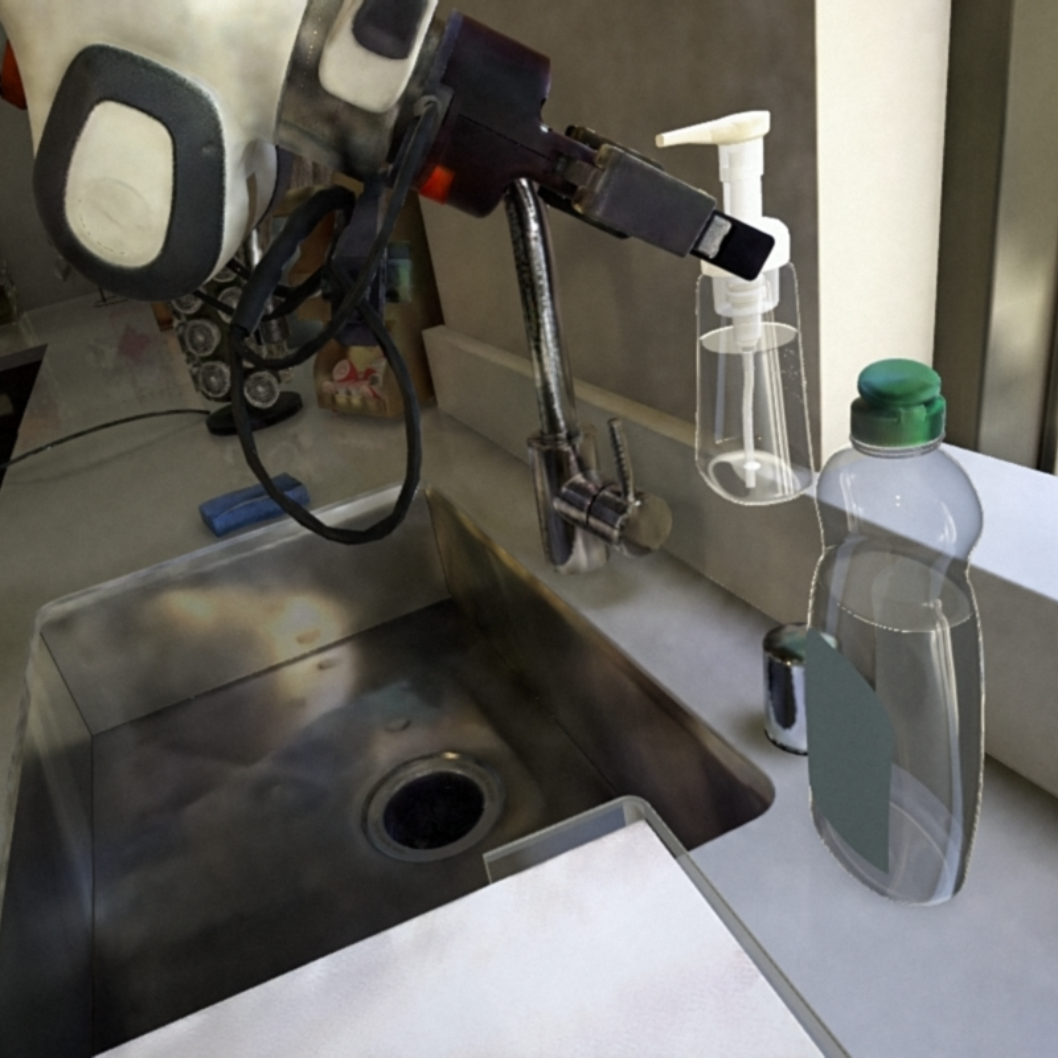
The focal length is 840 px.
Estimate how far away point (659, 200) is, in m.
0.345
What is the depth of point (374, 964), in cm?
19.0
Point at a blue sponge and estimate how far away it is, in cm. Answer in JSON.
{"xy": [233, 513], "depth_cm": 88.3}
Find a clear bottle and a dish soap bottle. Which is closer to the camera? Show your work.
Clear bottle: at (738, 377), depth ≈ 41.6 cm
Dish soap bottle: at (910, 540), depth ≈ 28.7 cm
Compare the depths: 28.7 < 41.6
Closer: dish soap bottle
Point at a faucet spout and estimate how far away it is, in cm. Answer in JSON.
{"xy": [554, 361], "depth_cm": 59.4}
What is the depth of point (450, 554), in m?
0.919
